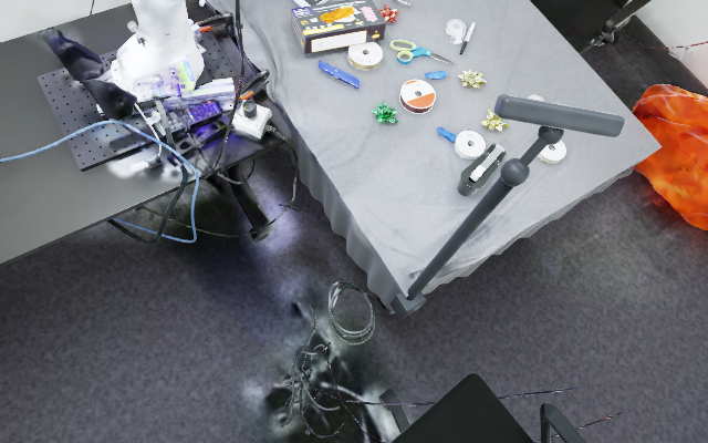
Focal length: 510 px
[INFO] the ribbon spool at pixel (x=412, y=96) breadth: 0.10 m
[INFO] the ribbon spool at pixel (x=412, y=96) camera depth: 1.41 m
